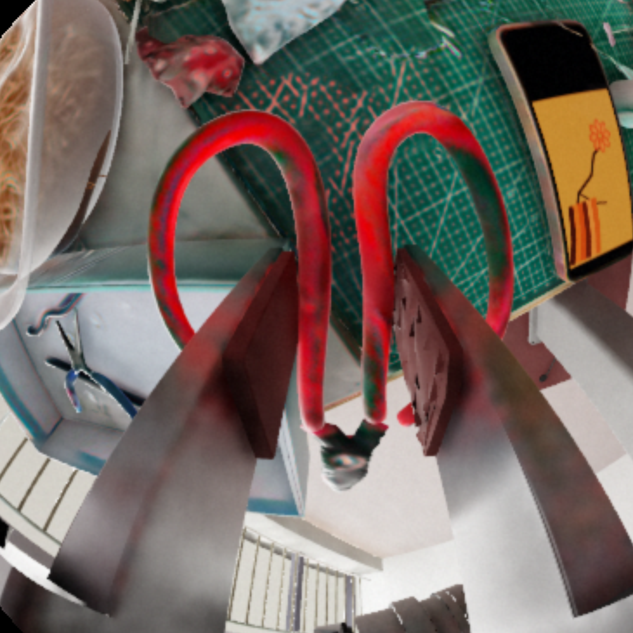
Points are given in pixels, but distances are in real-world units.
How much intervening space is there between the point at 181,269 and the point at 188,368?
10.5 centimetres

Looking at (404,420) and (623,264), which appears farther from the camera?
(623,264)

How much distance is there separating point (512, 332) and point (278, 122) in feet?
2.529

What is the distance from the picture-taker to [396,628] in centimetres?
12.0

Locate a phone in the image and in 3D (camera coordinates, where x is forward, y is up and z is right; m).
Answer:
(566,160), at (0.114, 0.088, 0.134)

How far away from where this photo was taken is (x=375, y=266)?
6.5 cm

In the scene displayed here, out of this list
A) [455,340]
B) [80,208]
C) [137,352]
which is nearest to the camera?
[455,340]

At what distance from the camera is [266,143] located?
0.055 m

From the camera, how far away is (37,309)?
0.202 metres

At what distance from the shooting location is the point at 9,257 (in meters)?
0.126

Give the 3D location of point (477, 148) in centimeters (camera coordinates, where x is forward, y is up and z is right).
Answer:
(5.1, 3.5, 3.2)

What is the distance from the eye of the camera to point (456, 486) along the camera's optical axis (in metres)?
0.033

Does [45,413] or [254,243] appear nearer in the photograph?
[254,243]

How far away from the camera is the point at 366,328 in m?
0.074

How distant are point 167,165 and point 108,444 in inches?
12.24

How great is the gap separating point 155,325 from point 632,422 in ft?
2.089

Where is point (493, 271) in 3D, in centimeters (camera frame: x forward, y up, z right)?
(6.5, 1.1, 4.2)

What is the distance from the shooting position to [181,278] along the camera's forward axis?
11.6 cm
